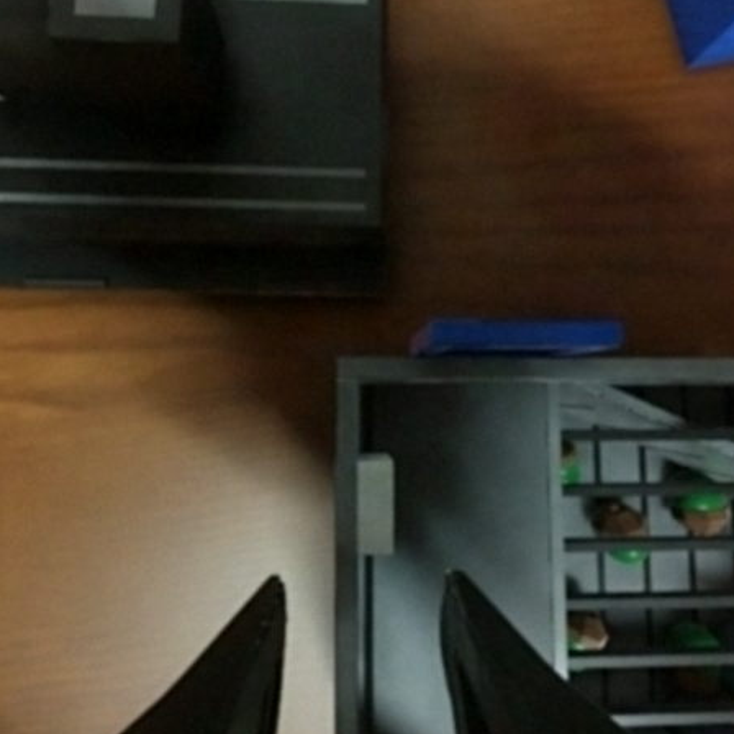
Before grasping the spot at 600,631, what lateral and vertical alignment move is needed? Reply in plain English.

Lining the jaws up with the spot at 600,631 requires a translation of 7 centimeters to the right and 4 centimeters down.

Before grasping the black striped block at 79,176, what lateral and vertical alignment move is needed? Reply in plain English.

Lining the jaws up with the black striped block at 79,176 requires a translation of 8 centimeters to the left and 9 centimeters up.

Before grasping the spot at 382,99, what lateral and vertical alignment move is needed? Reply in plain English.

Lining the jaws up with the spot at 382,99 requires a translation of 1 centimeter to the right and 11 centimeters up.

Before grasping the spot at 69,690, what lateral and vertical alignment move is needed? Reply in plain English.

Lining the jaws up with the spot at 69,690 requires a translation of 10 centimeters to the left and 7 centimeters down.

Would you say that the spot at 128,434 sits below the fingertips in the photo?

No.

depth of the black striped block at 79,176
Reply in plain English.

Looking through the camera, the black striped block at 79,176 is about 13 centimeters away.

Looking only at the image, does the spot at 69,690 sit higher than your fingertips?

No.

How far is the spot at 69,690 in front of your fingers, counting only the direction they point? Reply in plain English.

Projected onto the approach axis, the distance from the fingertips to the spot at 69,690 comes to 4 centimeters.

